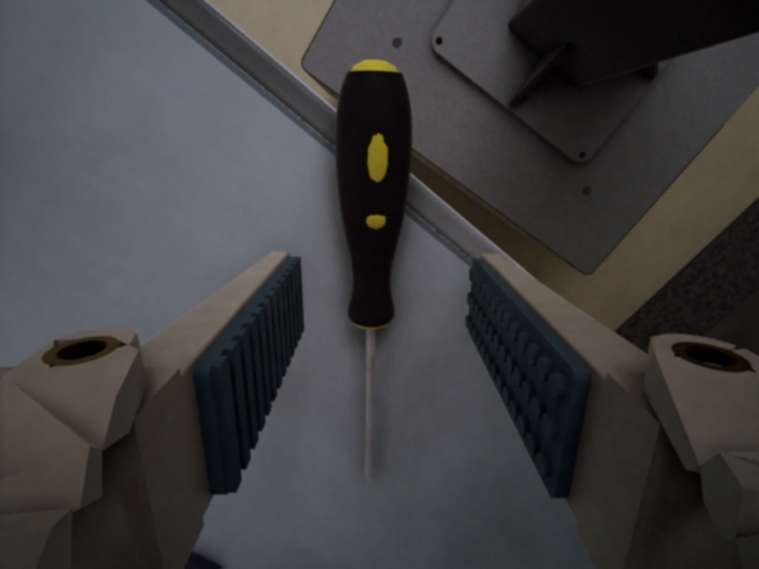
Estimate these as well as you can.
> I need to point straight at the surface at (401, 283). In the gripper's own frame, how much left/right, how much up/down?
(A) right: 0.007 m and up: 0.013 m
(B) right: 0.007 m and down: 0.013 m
(B)
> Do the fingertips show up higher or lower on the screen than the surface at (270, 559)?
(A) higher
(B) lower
(A)
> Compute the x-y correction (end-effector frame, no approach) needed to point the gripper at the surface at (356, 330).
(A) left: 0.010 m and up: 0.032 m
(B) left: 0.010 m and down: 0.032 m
(B)
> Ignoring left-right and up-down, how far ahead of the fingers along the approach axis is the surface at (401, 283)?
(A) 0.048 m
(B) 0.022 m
(A)
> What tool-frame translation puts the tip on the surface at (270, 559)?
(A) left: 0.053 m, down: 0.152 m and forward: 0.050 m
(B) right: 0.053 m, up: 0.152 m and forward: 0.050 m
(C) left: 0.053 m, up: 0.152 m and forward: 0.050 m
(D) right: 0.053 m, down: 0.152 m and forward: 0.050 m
(A)
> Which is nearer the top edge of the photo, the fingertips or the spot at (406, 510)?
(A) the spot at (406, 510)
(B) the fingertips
(B)
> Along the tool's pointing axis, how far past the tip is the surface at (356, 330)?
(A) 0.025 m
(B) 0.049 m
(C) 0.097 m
(B)
